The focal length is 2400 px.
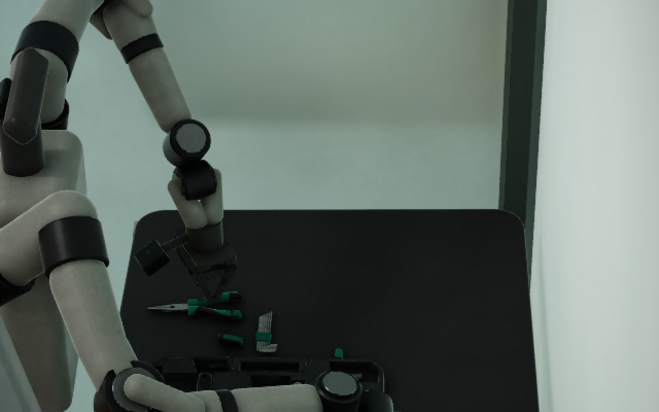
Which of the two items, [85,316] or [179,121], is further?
[179,121]

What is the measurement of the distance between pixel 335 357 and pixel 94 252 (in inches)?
27.27

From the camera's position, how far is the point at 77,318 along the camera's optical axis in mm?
3149

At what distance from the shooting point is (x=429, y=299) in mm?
3883

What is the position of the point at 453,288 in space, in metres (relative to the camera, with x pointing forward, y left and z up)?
(3.902, -0.202, -0.135)

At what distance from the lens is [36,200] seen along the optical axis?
3310 mm

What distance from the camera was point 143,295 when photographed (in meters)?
3.90

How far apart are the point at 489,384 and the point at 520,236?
36.8 centimetres

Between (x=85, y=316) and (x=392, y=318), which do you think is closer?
(x=85, y=316)

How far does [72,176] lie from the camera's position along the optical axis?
3368 mm

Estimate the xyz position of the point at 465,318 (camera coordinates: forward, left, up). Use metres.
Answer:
(3.845, -0.219, -0.181)

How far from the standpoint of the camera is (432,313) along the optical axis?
3855 mm

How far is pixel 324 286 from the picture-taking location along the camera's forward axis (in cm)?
390.9

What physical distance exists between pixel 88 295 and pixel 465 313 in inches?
34.84

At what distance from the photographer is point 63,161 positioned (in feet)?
11.08

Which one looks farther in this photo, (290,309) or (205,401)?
(290,309)

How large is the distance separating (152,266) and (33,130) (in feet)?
1.55
